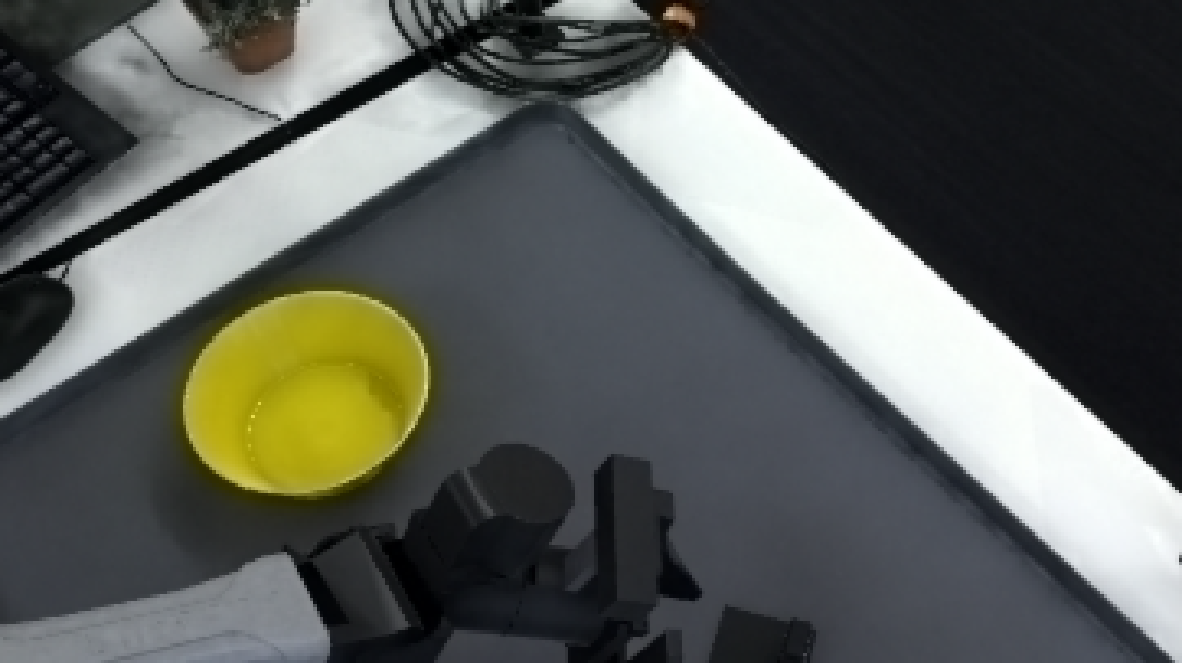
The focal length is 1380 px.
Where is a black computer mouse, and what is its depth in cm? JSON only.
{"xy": [8, 324], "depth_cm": 109.3}
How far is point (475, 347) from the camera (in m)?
1.143
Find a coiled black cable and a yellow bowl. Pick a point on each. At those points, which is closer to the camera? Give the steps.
Coiled black cable: at (563, 89), depth ≈ 129.1 cm
Yellow bowl: at (344, 396), depth ≈ 110.4 cm
Comparison: 110.4 < 129.1
Answer: yellow bowl
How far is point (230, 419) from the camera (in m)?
1.065
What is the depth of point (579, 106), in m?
1.305
